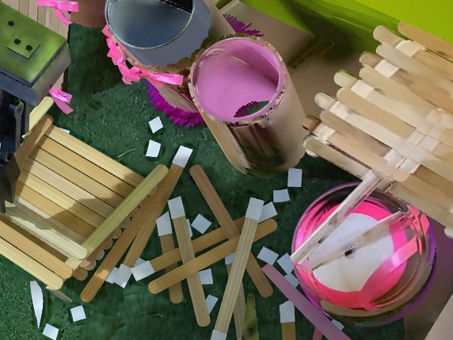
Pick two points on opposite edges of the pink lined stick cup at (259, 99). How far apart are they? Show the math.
True span: about 6.5 cm
Edge pixels: (210, 129), (291, 81)
Apparent span = sqrt((291 - 210)^2 + (129 - 81)^2) = 94 px
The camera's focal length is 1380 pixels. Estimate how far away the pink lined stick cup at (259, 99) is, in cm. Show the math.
Depth = focal length * true span / apparent span = 1380 * 6.5 / 94 = 95.4 cm
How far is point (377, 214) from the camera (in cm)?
97.4
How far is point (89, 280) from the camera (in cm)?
102.2
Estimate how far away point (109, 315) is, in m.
1.011
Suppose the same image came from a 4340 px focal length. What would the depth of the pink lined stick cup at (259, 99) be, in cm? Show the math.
Depth = focal length * true span / apparent span = 4340 * 6.5 / 94 = 300.1 cm
